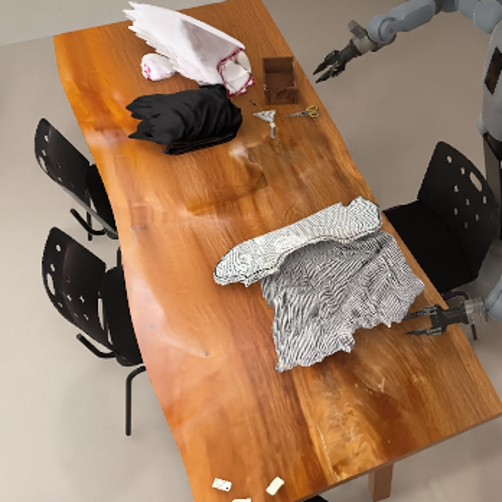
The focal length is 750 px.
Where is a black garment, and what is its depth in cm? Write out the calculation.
Position in the image: (204, 127)
Edges: (137, 129), (240, 111)
Apparent size = √((240 − 137)² + (129 − 111)²) = 105 px
Actual size ≈ 39.1 cm
Depth = focal length × actual size / apparent size = 750 × 39.1 / 105 = 279.3 cm
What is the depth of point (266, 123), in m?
2.93
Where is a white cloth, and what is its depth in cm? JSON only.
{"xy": [196, 38], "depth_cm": 297.1}
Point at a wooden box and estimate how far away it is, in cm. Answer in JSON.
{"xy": [277, 91], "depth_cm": 293.7}
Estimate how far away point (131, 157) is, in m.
2.83
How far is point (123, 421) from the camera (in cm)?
304.5
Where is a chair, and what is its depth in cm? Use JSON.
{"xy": [426, 221], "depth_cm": 302.5}
